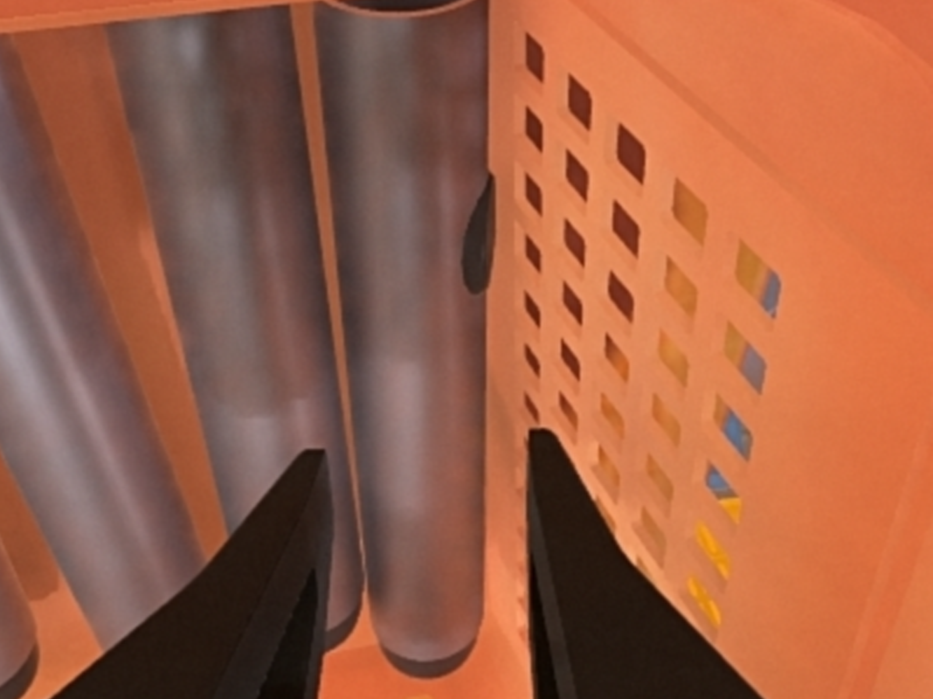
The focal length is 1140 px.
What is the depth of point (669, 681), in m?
0.090
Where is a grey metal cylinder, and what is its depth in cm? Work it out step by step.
Position in the image: (424, 368)
Opposite edges: (344, 341), (486, 328)
Apparent size = √((486 − 344)² + (341 − 328)²) = 143 px
Real size ≈ 2.2 cm
Distance = focal length × real size ÷ apparent size = 1140 × 2.2 ÷ 143 = 17.5 cm
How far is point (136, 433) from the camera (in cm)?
17.3
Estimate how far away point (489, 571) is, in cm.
24.1
